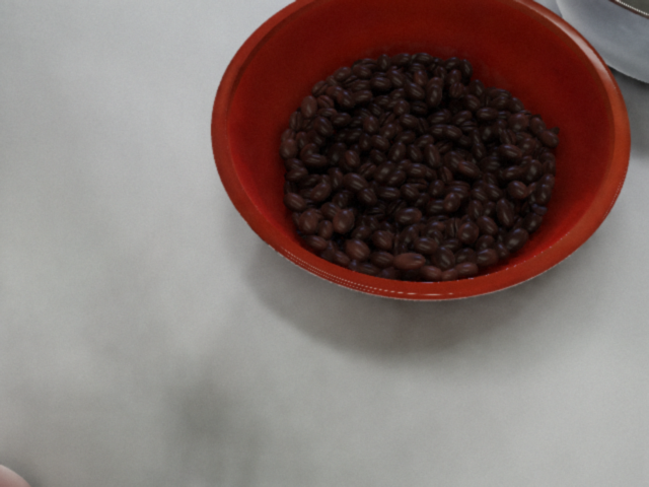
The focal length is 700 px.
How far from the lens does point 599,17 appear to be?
30.7cm

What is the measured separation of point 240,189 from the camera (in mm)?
259

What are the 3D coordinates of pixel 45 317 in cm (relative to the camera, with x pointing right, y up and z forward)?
(-11.9, -3.1, 29.7)

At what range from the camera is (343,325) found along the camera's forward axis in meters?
0.29

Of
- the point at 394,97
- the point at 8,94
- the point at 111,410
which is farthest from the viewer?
the point at 8,94

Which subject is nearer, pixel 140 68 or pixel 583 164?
pixel 583 164

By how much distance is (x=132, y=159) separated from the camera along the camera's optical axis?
1.107 feet

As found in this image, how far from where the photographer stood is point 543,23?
29.9 centimetres

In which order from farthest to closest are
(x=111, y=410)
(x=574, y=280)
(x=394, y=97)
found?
(x=394, y=97) → (x=574, y=280) → (x=111, y=410)

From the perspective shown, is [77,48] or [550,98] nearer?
[550,98]

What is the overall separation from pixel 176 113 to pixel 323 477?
19.3 cm

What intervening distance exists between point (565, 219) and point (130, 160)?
20.2 cm

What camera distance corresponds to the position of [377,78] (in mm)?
320

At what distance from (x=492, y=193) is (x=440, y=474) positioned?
0.12m

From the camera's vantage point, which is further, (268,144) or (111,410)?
(268,144)

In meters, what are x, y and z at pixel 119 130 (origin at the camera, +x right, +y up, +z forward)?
(-0.102, 0.056, 0.347)

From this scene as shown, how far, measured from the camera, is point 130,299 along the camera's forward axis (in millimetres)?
300

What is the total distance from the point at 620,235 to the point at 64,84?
0.28 m

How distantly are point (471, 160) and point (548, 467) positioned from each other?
5.22 inches

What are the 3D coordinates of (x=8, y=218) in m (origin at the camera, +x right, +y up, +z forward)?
(-0.147, 0.012, 0.323)

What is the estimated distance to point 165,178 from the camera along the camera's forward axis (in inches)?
13.05

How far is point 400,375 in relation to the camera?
0.28 meters

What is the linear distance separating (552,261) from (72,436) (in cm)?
19.2
